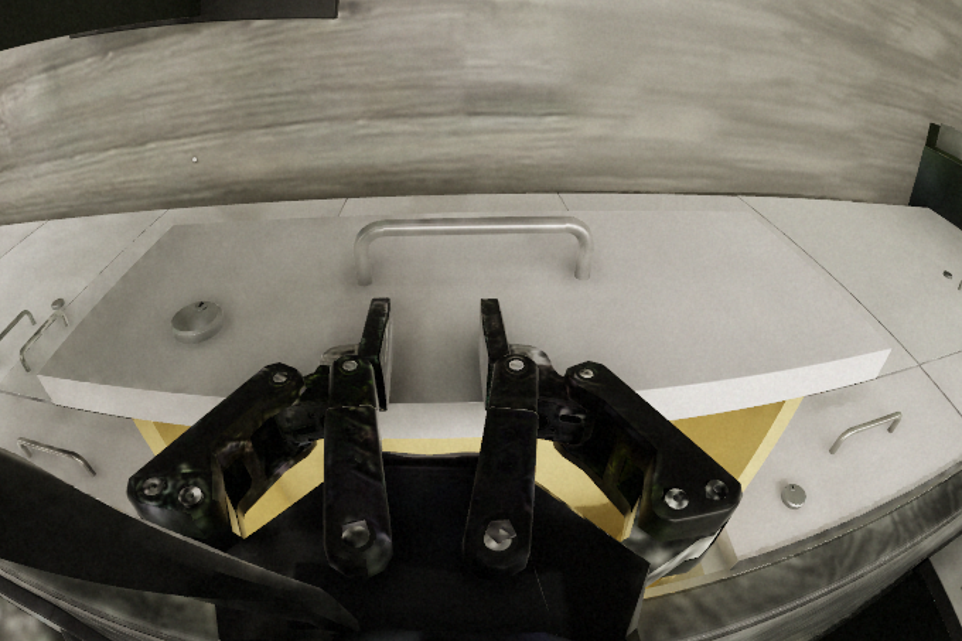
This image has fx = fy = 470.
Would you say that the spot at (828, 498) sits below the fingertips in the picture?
Yes.
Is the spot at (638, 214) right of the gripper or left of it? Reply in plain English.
Pretty sure it's right.
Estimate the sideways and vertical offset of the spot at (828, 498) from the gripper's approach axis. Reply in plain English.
You'd move 13.3 inches to the right and 8.3 inches down.
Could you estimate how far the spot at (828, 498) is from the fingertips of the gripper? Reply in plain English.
About 15.7 inches.
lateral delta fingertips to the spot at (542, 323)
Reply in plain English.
It's 1.7 inches to the right.
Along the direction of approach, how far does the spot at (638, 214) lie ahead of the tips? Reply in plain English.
Still 4.6 inches.
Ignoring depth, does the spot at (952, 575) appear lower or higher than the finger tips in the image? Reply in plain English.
In the image, the spot at (952, 575) appears lower than the finger tips.
